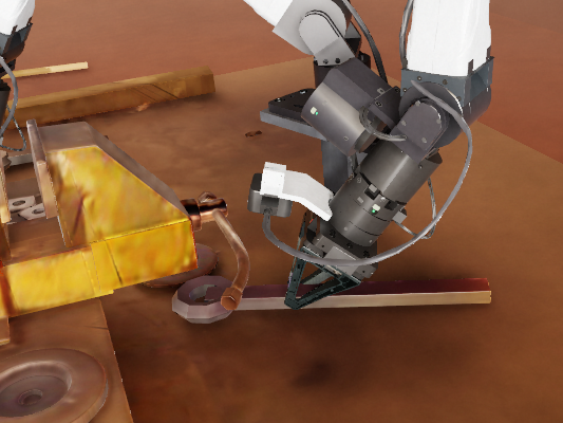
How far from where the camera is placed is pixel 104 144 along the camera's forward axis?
2.106 ft

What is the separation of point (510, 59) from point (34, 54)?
1084mm

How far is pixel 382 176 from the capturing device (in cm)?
74.6

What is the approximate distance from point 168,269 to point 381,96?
0.244m

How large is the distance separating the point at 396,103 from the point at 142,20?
1.560 meters

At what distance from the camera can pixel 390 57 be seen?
64.49 inches

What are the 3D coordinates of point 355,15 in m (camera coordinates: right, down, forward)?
(0.078, -0.207, 0.885)

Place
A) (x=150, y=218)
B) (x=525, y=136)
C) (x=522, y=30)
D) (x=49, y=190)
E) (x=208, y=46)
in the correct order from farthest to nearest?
1. (x=208, y=46)
2. (x=522, y=30)
3. (x=525, y=136)
4. (x=150, y=218)
5. (x=49, y=190)

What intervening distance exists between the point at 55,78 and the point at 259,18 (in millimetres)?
565

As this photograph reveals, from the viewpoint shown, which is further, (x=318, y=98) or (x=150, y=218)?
(x=318, y=98)

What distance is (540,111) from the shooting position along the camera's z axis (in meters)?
1.283

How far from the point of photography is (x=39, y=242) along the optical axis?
0.646 m

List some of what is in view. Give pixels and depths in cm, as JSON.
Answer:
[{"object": "long thin tan strip", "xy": [45, 68], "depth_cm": 177.3}, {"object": "spanner", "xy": [400, 294], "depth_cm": 81.5}]

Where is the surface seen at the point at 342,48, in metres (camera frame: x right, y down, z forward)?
(0.063, -0.169, 0.867)

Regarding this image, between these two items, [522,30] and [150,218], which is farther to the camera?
[522,30]

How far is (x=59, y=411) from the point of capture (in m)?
0.514

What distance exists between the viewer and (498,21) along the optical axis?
1.806 metres

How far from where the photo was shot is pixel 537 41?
1.637 metres
